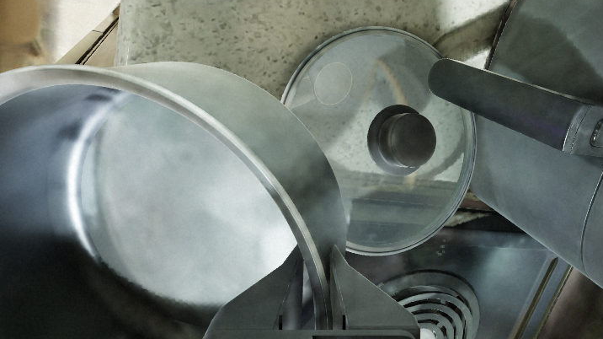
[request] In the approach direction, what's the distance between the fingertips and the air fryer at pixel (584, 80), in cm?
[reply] 12.4 cm
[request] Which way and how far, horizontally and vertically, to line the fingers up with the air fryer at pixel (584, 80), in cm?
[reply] 19.2 cm to the right, 8.7 cm up
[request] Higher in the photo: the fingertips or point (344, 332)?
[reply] the fingertips
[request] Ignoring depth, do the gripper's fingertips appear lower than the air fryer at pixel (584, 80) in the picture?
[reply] yes
